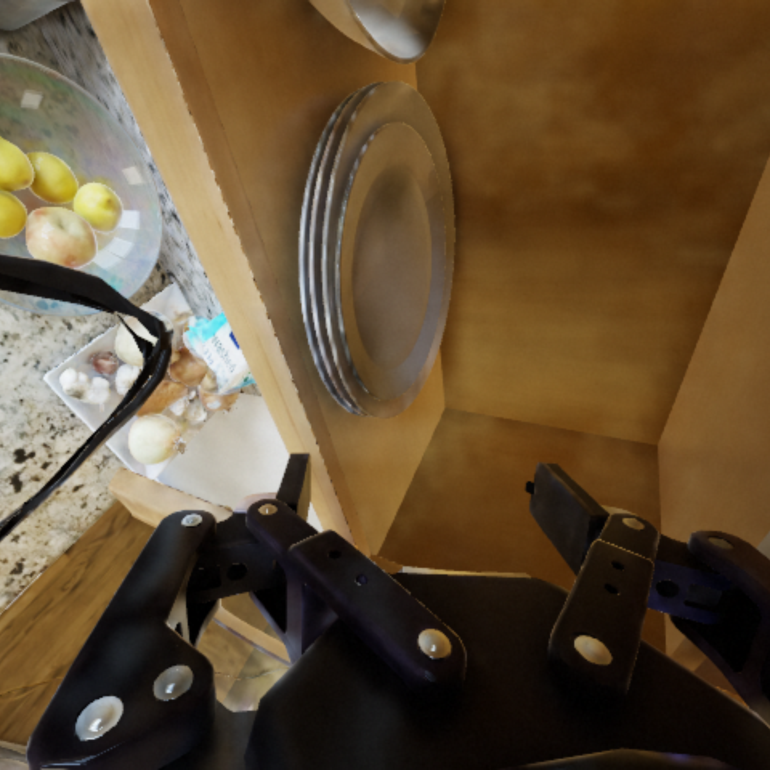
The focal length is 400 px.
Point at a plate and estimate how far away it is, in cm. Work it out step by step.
Location: (376, 228)
Endpoints: (390, 123), (390, 400)
Size in the image = 400 − 123 = 277 px
Real size ≈ 21.3 cm
Distance from the camera = focal length × real size / size in the image = 400 × 21.3 / 277 = 30.8 cm
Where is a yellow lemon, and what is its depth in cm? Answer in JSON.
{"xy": [60, 177], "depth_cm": 53.0}
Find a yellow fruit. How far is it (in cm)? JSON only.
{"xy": [2, 212], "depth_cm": 48.6}
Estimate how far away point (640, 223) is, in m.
0.392
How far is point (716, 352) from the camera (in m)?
0.372
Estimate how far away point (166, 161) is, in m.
0.219
